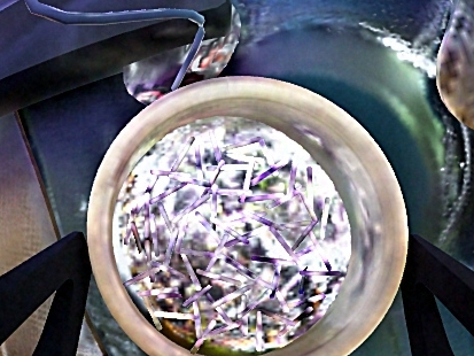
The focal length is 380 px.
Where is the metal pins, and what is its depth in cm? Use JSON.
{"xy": [155, 272], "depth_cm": 10.6}
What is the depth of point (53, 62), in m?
0.107
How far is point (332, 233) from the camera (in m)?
0.109
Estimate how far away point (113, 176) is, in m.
0.108
